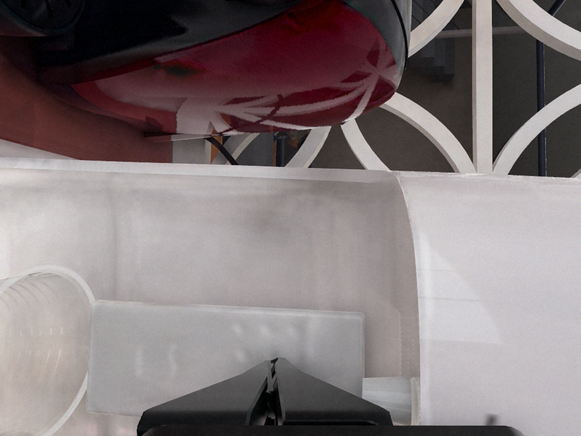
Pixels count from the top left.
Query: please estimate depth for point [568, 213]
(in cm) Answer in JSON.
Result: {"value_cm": 13.1}
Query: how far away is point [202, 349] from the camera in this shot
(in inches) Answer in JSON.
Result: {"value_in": 6.6}
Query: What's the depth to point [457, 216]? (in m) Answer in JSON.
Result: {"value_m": 0.135}
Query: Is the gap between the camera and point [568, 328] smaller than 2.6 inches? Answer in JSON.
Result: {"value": false}
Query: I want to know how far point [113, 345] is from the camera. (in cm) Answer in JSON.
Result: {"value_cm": 17.3}
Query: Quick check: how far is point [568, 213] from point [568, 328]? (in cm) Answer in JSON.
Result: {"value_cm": 3.5}
